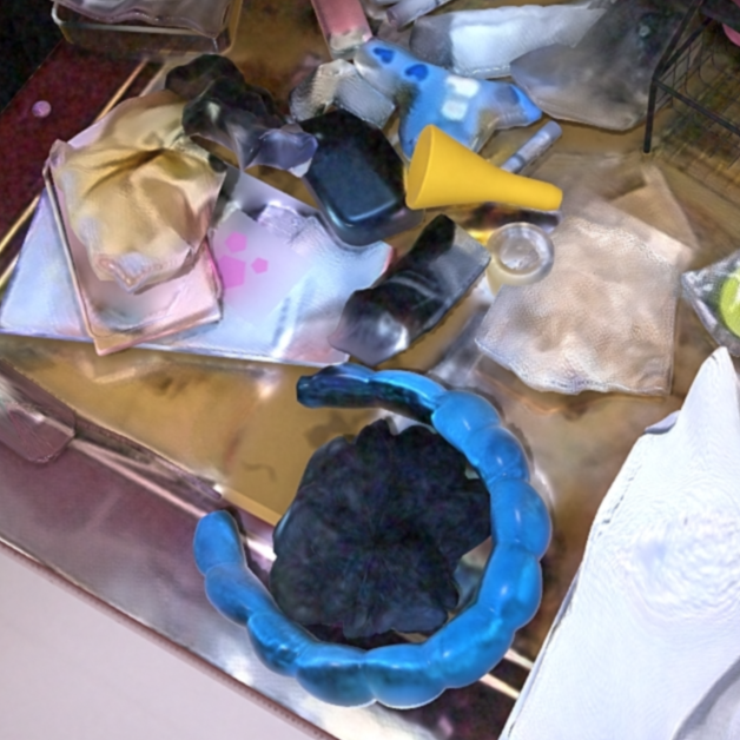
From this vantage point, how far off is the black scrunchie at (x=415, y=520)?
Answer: From where the picture was taken, the black scrunchie at (x=415, y=520) is about 63.9 cm away.
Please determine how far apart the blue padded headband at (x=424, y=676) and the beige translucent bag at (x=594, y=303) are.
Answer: The 3D distance between the blue padded headband at (x=424, y=676) and the beige translucent bag at (x=594, y=303) comes to 22.9 cm.
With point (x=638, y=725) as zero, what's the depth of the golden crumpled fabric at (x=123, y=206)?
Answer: Measured from the camera, the golden crumpled fabric at (x=123, y=206) sits behind point (x=638, y=725) by 29.9 cm.
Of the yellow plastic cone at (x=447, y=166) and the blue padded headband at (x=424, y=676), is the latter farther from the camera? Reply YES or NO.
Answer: NO
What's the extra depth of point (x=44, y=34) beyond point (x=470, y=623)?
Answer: With point (x=470, y=623) set to zero depth, point (x=44, y=34) sits at 50.3 cm.
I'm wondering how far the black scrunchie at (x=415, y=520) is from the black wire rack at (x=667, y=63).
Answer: Measured point to point, the black wire rack at (x=667, y=63) and the black scrunchie at (x=415, y=520) are 28.6 cm apart.
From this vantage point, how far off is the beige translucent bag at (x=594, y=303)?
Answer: Along the camera's viewing axis, the beige translucent bag at (x=594, y=303) is 69.3 cm out.
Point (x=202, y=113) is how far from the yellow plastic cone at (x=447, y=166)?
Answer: Straight-line distance, the yellow plastic cone at (x=447, y=166) to point (x=202, y=113): 13.6 cm.
